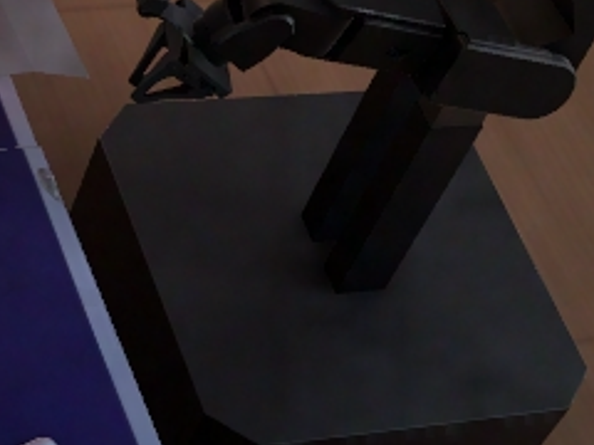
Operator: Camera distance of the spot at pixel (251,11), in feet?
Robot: Roughly 6.7 ft
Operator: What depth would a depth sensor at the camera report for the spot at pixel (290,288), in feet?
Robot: Roughly 9.3 ft
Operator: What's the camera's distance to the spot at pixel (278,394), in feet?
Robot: Roughly 8.9 ft
